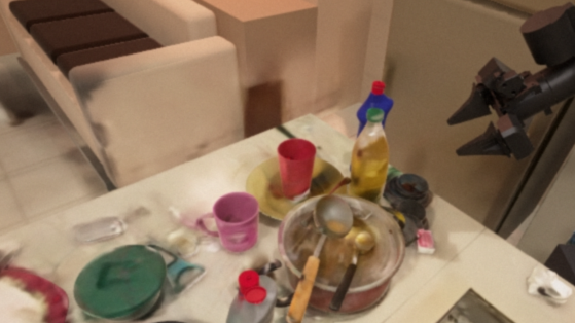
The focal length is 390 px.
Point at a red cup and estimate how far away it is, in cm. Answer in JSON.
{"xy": [294, 181], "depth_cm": 83.3}
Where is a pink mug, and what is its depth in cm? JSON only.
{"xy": [243, 237], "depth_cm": 72.9}
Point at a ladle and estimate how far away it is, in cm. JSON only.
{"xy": [331, 224], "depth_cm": 73.1}
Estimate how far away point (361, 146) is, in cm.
74.6
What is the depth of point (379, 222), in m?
0.75
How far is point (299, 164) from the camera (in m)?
0.80
